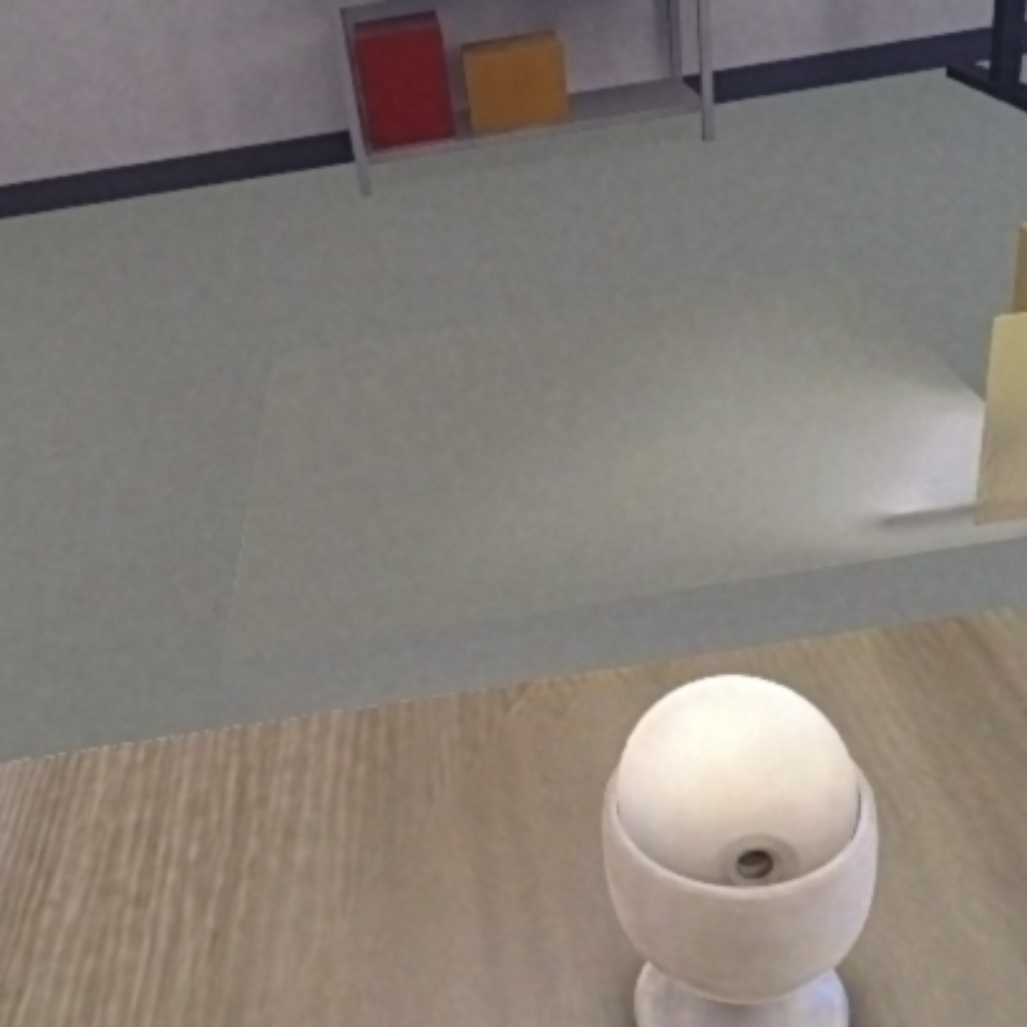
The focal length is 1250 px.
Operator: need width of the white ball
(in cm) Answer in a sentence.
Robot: The estimated width of the white ball is 4.0 centimeters.
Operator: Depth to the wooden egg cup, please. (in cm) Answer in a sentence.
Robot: The picture puts the wooden egg cup at a depth of 24.0 centimeters.
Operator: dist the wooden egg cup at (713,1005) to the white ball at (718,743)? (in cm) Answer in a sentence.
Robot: Measured point to point, the wooden egg cup at (713,1005) and the white ball at (718,743) are 6.5 centimeters apart.
